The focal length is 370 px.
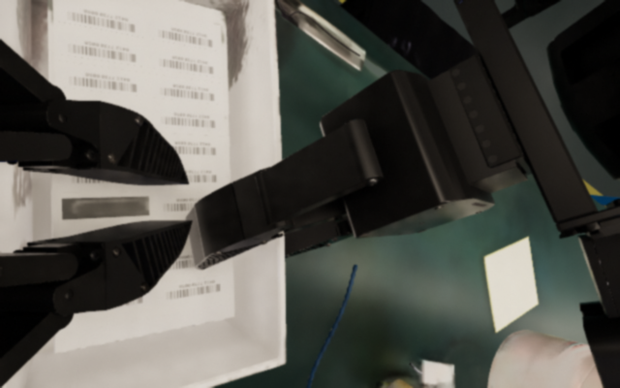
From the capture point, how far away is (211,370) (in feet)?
0.619

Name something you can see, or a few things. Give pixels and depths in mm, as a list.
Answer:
- white paper (505, 305): 461 mm

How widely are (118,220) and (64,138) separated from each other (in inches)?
3.98

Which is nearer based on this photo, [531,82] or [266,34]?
[531,82]

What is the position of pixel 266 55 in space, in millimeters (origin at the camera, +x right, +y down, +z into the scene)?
(-24, -78, 208)

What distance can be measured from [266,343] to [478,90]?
6.72 inches

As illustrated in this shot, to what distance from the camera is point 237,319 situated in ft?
0.808

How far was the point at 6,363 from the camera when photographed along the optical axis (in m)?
0.086

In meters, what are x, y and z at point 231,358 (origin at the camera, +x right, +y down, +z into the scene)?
(-0.044, 0.091, 0.202)

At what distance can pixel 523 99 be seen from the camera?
127 mm

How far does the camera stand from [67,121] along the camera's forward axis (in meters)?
0.105

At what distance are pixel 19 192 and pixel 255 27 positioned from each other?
15.2cm

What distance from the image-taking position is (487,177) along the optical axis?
0.429 ft

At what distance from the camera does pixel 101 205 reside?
189mm

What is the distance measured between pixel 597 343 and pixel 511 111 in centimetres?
7.8

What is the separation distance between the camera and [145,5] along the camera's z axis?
0.206m

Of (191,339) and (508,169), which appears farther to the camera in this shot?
(191,339)

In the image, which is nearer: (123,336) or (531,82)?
(531,82)
